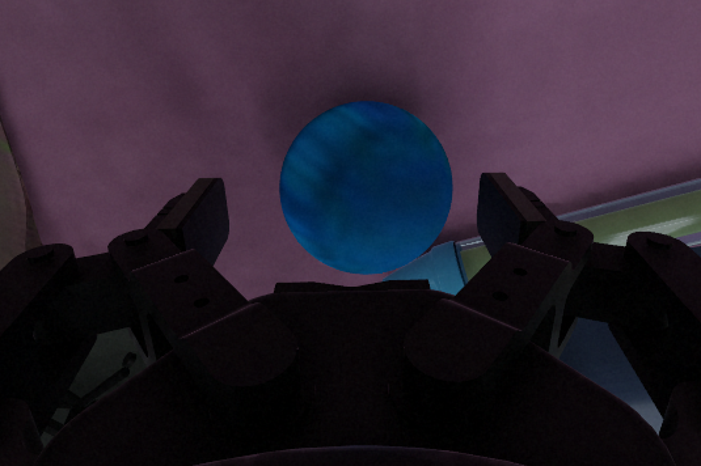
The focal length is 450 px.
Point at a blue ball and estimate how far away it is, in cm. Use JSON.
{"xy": [358, 166], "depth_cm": 13.7}
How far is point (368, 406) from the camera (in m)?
0.062
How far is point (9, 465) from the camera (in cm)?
6.2
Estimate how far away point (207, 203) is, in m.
0.131
